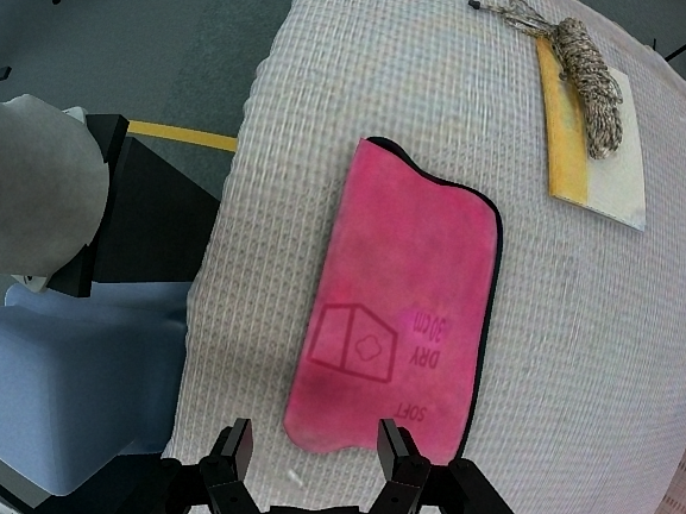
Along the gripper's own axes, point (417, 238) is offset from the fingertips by three inches to the right, four inches up and three inches forward.
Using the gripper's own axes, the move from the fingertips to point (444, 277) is four inches to the right, three inches up and three inches forward.
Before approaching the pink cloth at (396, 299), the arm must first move two inches to the right and two inches up.
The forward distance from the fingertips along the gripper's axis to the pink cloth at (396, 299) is three inches.
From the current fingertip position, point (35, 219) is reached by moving eight inches to the left, five inches up and one inch forward.
